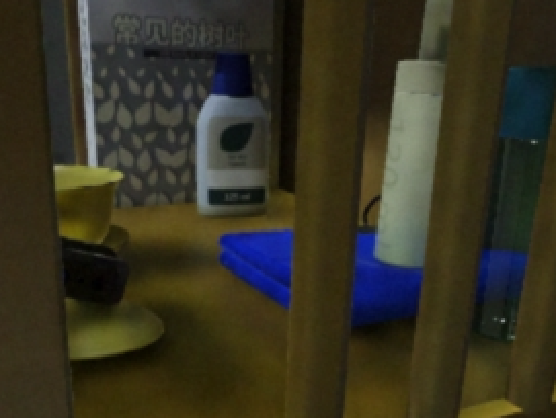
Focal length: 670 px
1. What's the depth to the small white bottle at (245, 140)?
23.0 inches
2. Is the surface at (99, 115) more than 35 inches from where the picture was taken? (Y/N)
N
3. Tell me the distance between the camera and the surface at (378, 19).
22.2 inches
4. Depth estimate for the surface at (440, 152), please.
8.1 inches
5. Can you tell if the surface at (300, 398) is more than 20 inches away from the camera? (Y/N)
N
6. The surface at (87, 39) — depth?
23.2 inches
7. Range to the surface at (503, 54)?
7.8 inches
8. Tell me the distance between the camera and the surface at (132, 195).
24.6 inches
